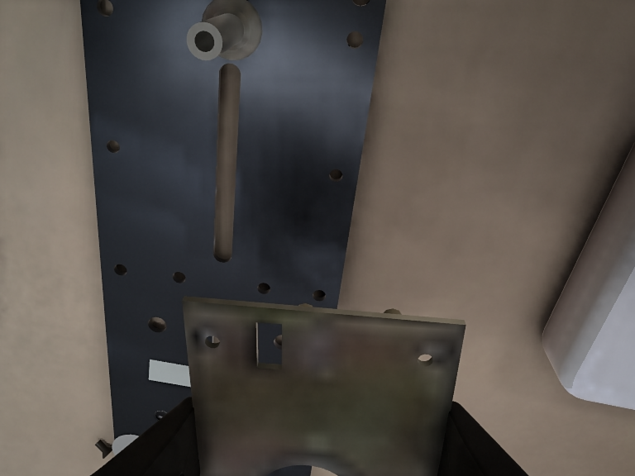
(1) Please compute the straight-line distance between the metal plate at pixel column 365, row 392 and pixel column 597, row 347. Give it in m. Roughly is fine.
Solution: That's roughly 0.08m.
(2) the depth at pixel column 597, row 347, in m? Roughly is fine.
Solution: About 0.14m from the camera.
(3) In this picture, how far from the camera is pixel column 137, row 392, in m? Roughly is fine.
Solution: Around 0.18m.
(4) depth from camera for pixel column 51, row 283
Give it in m. Roughly is fine.
Solution: Depth: 0.17m.
(5) Estimate the distance from the camera to the metal plate at pixel column 365, row 392. Give it in m. Roughly is fine.
Solution: It's roughly 0.10m from the lens.
(6) Please tell me the depth of pixel column 202, row 41 as seen from the camera. Give it in m. Roughly is fine.
Solution: It's about 0.11m away.
(7) Looking at this photo, what's the depth of pixel column 69, row 295, in m? Roughly is fine.
Solution: Somewhere near 0.17m.
(8) So how far away from us is pixel column 386, row 441 in this picture, in m? Roughly is fine.
Solution: Maybe 0.11m.
